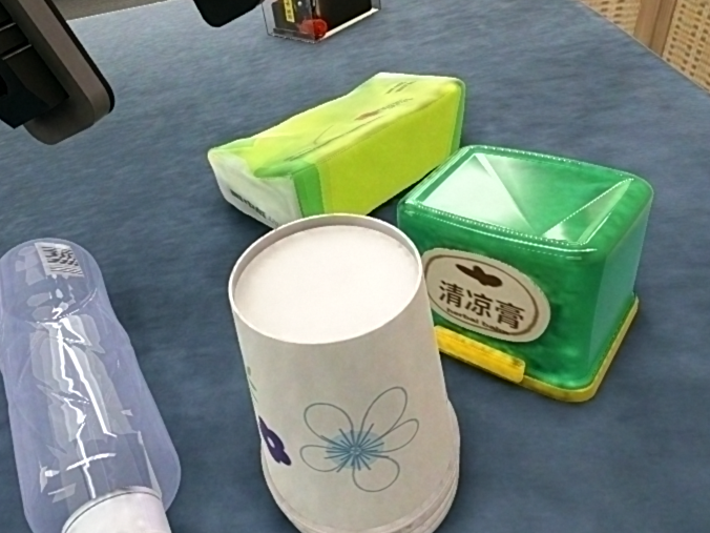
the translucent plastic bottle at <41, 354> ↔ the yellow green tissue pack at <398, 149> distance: 22.0 centimeters
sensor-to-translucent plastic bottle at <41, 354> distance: 19.9 centimeters
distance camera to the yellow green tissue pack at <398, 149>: 32.2 centimeters
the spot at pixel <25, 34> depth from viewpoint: 9.2 centimeters
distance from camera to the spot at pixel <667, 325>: 24.6 centimeters
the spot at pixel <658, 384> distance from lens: 22.4 centimeters
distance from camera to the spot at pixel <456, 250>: 21.0 centimeters
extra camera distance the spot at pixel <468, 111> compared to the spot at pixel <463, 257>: 21.1 centimeters
